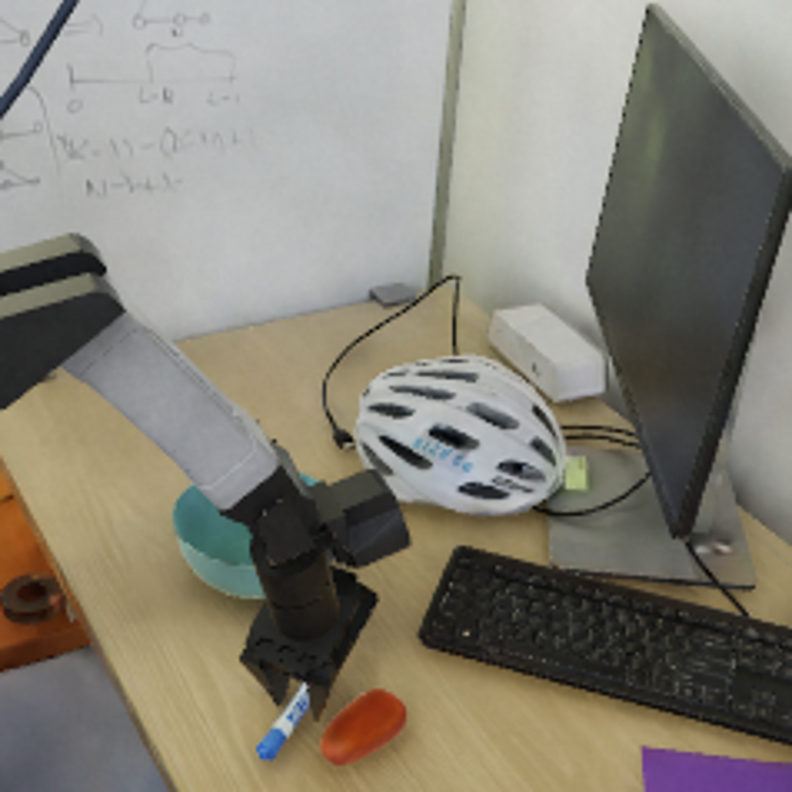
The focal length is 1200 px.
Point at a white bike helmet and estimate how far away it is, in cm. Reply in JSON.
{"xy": [500, 424], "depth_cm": 135.6}
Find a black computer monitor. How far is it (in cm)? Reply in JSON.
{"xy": [733, 204], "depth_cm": 99.7}
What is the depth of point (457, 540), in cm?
131.6
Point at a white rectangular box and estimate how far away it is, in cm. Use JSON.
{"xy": [517, 327], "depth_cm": 163.4}
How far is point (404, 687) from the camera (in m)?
1.120
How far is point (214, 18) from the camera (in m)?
1.511
